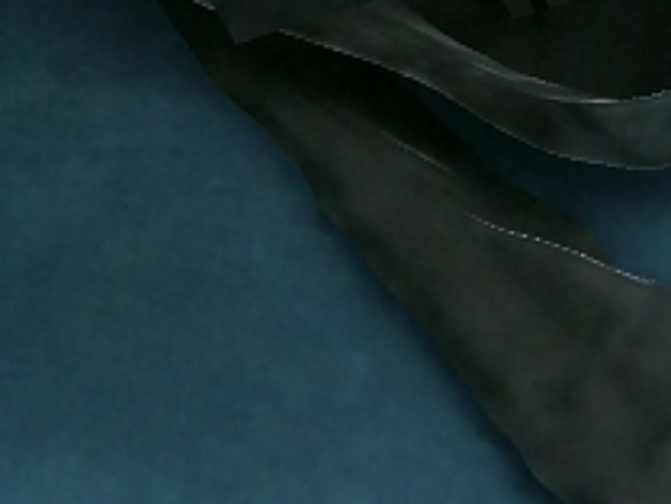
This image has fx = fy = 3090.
Relative to the camera, the point at x=335, y=72 sits at a depth of 27.1 inches.
The depth at the point at x=316, y=40 is 26.3 inches.
The estimated depth of the point at x=601, y=467 from the camera is 25.1 inches.
The point at x=666, y=162 has a depth from the camera of 25.3 inches.
A string stretched from the point at x=316, y=40 to the point at x=457, y=264 would measure 2.3 inches.
Measured in 3D, the distance from the point at x=601, y=467 to the point at x=335, y=72 is 4.4 inches.
Along the camera's viewing axis, the point at x=479, y=380 is 25.6 inches out.
